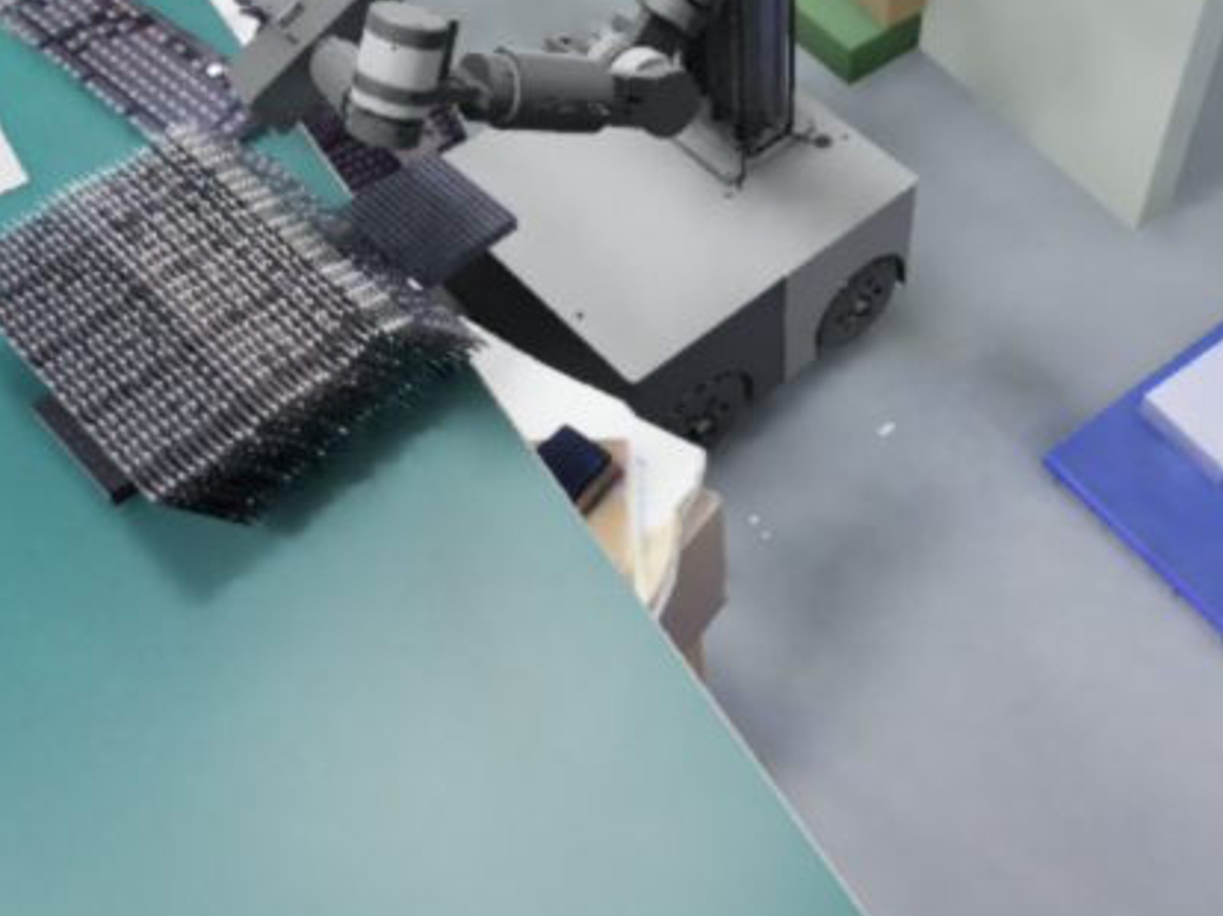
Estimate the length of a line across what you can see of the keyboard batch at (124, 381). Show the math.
True size ~ 12.4 cm
Edges: (86, 427), (179, 316)
Size in pixels = sqrt((179 - 86)**2 + (427 - 316)**2) = 145 px
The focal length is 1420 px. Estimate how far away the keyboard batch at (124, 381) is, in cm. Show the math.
Depth = focal length * true size / size in pixels = 1420 * 12.4 / 145 = 121.4 cm
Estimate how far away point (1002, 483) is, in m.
2.231
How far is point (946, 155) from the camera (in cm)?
267.8
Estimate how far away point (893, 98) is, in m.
2.770
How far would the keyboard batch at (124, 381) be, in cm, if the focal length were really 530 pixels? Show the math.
Depth = focal length * true size / size in pixels = 530 * 12.4 / 145 = 45.3 cm
